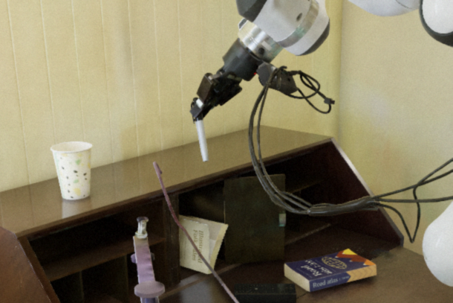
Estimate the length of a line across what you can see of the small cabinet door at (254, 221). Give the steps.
Actual span ≈ 22.4 cm
Endpoints: (253, 176), (255, 261)
Apparent span = √((255 − 253)² + (261 − 176)²) = 85 px
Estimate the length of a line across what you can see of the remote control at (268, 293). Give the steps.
Actual span ≈ 13.7 cm
Endpoints: (234, 293), (296, 293)
Apparent span = 296 − 234 = 62 px
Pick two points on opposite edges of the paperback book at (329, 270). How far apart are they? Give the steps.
Actual span ≈ 20.3 cm
Endpoints: (289, 279), (370, 261)
Apparent span = √((370 − 289)² + (279 − 261)²) = 83 px
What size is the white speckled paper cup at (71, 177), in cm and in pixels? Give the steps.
Actual span ≈ 13.2 cm
Endpoints: (71, 141), (71, 199)
Apparent span = 199 − 141 = 58 px
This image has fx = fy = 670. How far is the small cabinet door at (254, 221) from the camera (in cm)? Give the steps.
Distance from the camera = focal length × actual span ÷ apparent span = 670 × 22.4 ÷ 85 = 176.6 cm
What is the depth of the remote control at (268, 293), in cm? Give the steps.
Distance from the camera = focal length × actual span ÷ apparent span = 670 × 13.7 ÷ 62 = 148.0 cm
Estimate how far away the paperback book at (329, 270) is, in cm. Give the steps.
Distance from the camera = focal length × actual span ÷ apparent span = 670 × 20.3 ÷ 83 = 163.9 cm
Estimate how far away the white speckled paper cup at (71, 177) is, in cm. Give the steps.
Distance from the camera = focal length × actual span ÷ apparent span = 670 × 13.2 ÷ 58 = 152.5 cm
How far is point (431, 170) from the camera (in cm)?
215.4
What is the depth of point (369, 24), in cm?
219.1
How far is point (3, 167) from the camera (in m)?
1.55
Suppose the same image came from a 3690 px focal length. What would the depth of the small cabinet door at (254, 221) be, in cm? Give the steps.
Distance from the camera = focal length × actual span ÷ apparent span = 3690 × 22.4 ÷ 85 = 972.4 cm
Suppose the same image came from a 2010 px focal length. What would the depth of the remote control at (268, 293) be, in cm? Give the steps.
Distance from the camera = focal length × actual span ÷ apparent span = 2010 × 13.7 ÷ 62 = 444.1 cm
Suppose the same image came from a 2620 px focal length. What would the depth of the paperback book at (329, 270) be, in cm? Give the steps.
Distance from the camera = focal length × actual span ÷ apparent span = 2620 × 20.3 ÷ 83 = 640.8 cm
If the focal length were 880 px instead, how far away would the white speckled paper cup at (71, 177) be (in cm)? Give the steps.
Distance from the camera = focal length × actual span ÷ apparent span = 880 × 13.2 ÷ 58 = 200.3 cm
